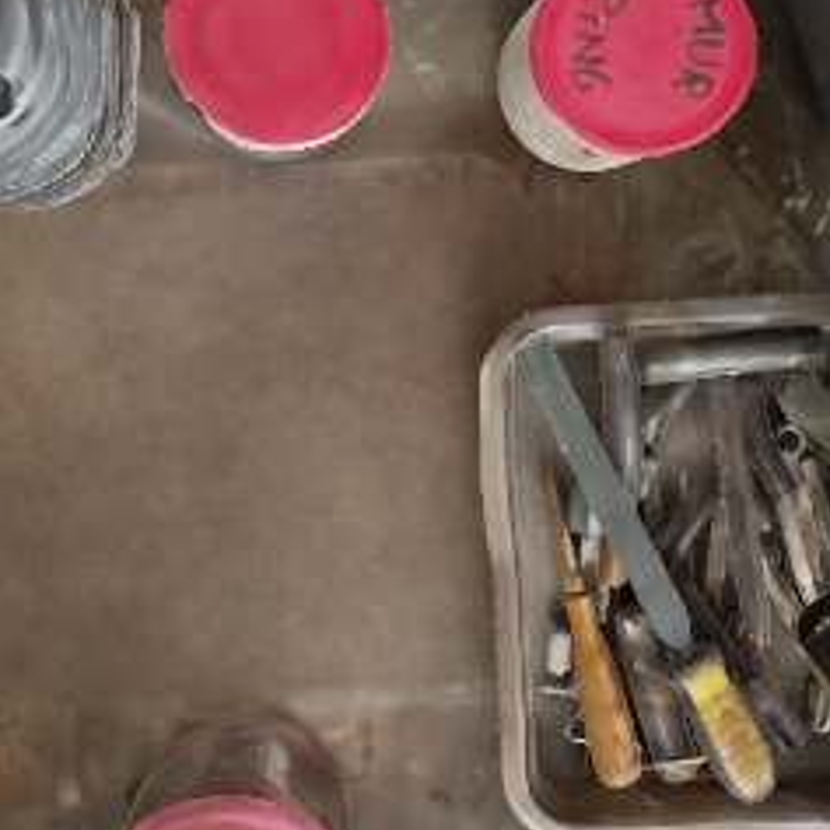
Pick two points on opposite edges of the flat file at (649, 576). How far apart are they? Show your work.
Physical size ≈ 27.2 cm
Edge pixels: (531, 339), (760, 798)
Size in the image = √((760 − 531)² + (798 − 339)²) = 513 px
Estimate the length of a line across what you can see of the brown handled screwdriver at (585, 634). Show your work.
Physical size ≈ 18.3 cm
Edge pixels: (540, 451), (623, 784)
Size in the image = √((623 − 540)² + (784 − 451)²) = 343 px
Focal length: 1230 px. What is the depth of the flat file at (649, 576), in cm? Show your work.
Depth = focal length × physical size / size in the image = 1230 × 27.2 / 513 = 65.2 cm
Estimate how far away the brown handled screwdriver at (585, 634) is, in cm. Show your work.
Depth = focal length × physical size / size in the image = 1230 × 18.3 / 343 = 65.6 cm
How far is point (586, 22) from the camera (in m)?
0.586
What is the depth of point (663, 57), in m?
0.586
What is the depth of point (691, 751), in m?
0.681
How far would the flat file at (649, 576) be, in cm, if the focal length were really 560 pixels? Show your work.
Depth = focal length × physical size / size in the image = 560 × 27.2 / 513 = 29.7 cm
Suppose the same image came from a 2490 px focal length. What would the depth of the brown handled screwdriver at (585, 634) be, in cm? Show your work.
Depth = focal length × physical size / size in the image = 2490 × 18.3 / 343 = 132.8 cm
